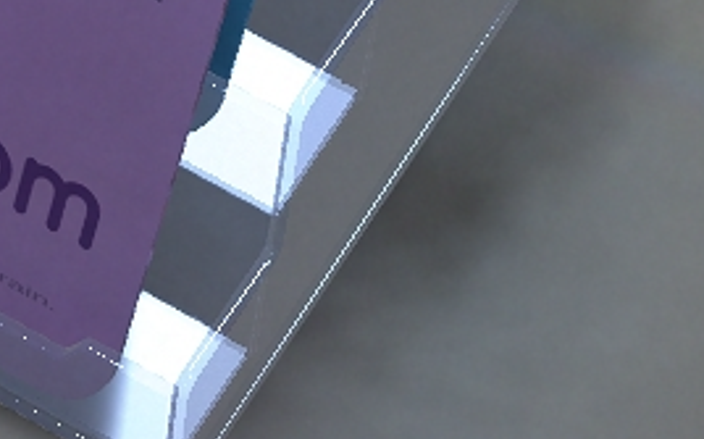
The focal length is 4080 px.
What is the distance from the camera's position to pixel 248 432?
1.508ft

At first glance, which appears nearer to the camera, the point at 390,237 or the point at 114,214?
the point at 114,214

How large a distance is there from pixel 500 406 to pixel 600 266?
2.1 centimetres

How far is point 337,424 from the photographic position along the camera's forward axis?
0.460 meters

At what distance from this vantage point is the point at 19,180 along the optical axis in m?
0.441

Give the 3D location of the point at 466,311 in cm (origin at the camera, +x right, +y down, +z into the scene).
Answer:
(1.3, 1.1, 46.6)

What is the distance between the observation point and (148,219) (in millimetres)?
436

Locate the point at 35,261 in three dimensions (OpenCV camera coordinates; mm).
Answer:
(-34, 5, 446)

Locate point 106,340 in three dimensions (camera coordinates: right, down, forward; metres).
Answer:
(-0.027, 0.013, 0.446)

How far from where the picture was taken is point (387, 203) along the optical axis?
472 mm

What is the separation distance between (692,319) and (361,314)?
0.124 ft

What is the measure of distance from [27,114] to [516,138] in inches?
2.63

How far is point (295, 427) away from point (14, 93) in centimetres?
5.3

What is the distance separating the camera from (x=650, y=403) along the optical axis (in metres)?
0.461

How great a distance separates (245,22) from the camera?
429 millimetres

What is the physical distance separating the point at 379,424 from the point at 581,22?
2.25 inches

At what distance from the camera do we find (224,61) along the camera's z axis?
433 mm

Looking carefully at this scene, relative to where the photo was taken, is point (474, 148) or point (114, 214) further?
point (474, 148)

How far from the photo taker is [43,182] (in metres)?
0.440

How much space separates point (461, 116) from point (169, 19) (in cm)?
6.4
